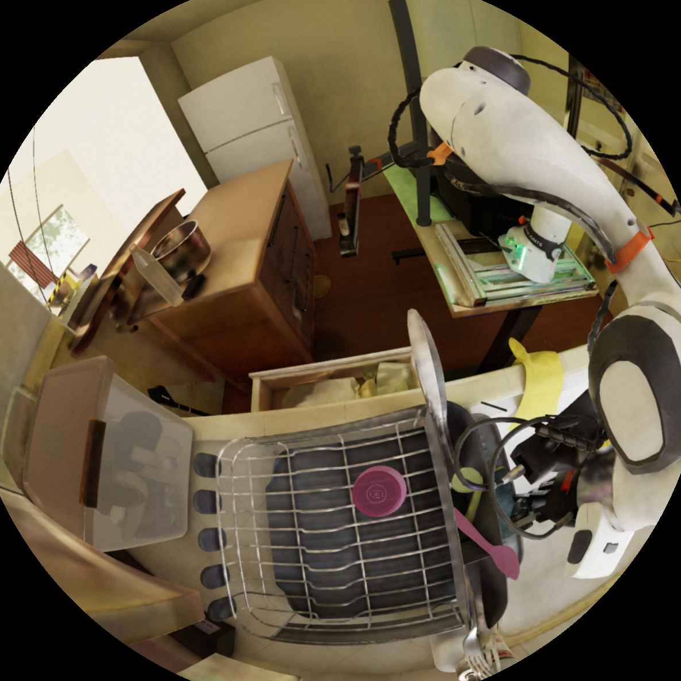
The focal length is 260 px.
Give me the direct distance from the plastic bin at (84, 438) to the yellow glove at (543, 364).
Straight line: 31.0 inches.
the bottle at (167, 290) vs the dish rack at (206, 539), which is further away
My answer is the bottle.
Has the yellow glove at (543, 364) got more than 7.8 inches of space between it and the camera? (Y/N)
Y
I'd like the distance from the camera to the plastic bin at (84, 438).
About 8.6 inches.
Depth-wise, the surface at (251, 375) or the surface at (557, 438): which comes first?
That would be the surface at (557, 438).
